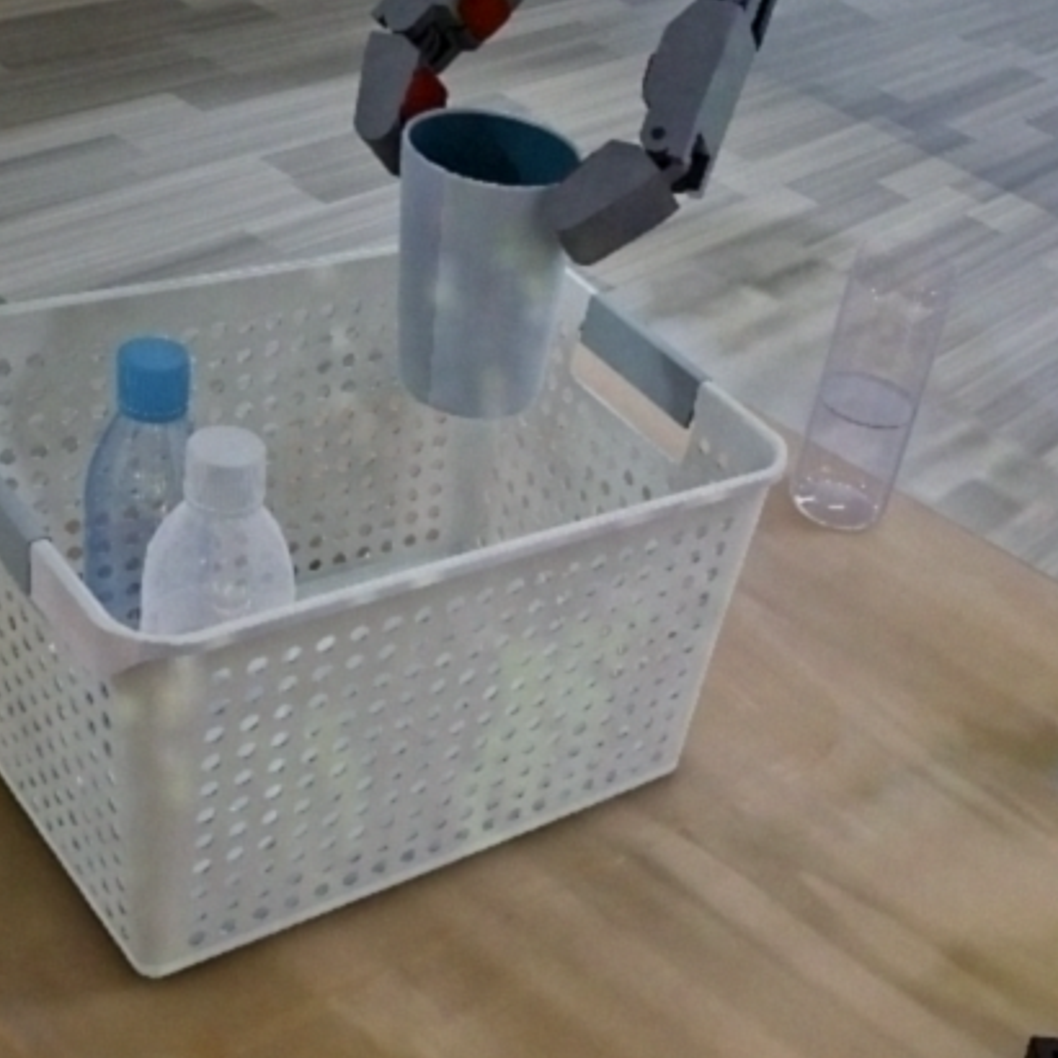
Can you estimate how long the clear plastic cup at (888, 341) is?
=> Approx. 19.4 cm.
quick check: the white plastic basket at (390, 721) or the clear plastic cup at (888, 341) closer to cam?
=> The white plastic basket.
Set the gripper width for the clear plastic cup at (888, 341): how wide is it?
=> Approx. 6.7 cm.
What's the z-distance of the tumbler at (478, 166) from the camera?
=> Approx. 82.3 cm.
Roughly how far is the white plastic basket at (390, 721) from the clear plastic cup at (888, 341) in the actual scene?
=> Approx. 47.4 cm.
